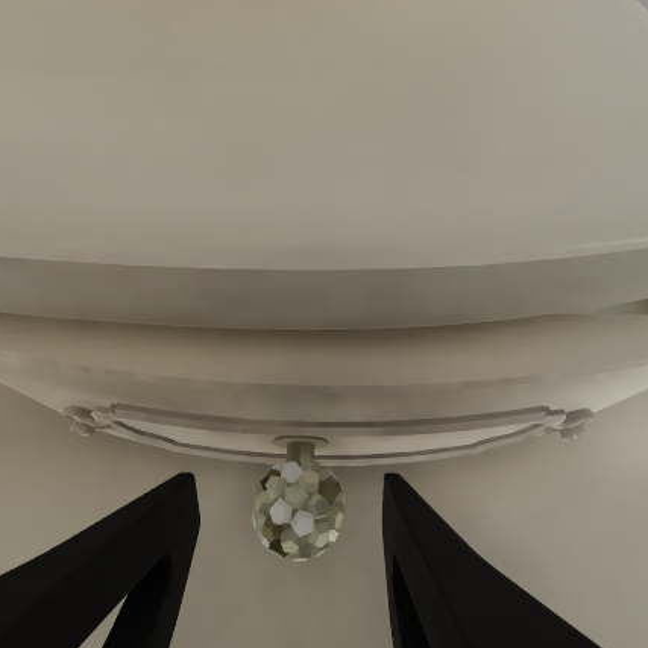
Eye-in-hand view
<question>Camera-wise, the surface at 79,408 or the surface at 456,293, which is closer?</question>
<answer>The surface at 456,293</answer>
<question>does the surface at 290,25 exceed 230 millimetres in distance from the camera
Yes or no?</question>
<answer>No</answer>
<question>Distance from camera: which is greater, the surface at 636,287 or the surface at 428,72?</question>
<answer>The surface at 428,72</answer>
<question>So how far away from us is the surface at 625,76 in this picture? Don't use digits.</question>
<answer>Eighty-three millimetres</answer>
